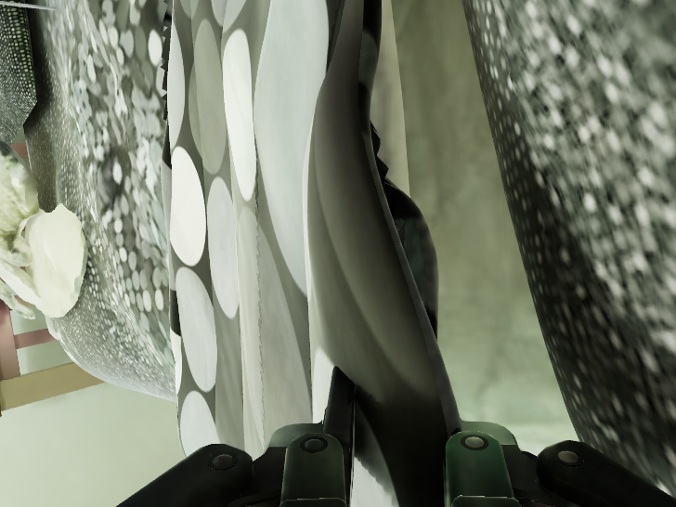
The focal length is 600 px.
<question>Work out how far the surface at [378, 422] is from the cream crumpled cloth seen at [52, 250]. Report lengths in millimetres.</question>
<answer>1172 mm.</answer>
<question>Work out how far the dark speckled pillow seen at [6, 44] is from the surface at [617, 166]. Report lengths in millimetres.</question>
<answer>1348 mm.</answer>
<question>Work out how far the surface at [551, 190] is from the surface at [337, 82]. Report lengths in millimetres.</question>
<answer>75 mm.</answer>
<question>Work out how far the surface at [14, 169] is from the surface at [581, 183]. Report lengths in millimetres.</question>
<answer>1281 mm.</answer>
<question>Find the distance between the cream crumpled cloth seen at [52, 250] and the camera. Report lengths in millimetres.</question>
<answer>1181 mm.</answer>
<question>Distance of the surface at [378, 422] from the lens? Report lengths in millimetres.</question>
<answer>149 mm.</answer>
<question>Which is further into the scene, the surface at [581, 183] or the dark speckled pillow seen at [6, 44]?</question>
<answer>The dark speckled pillow seen at [6, 44].</answer>
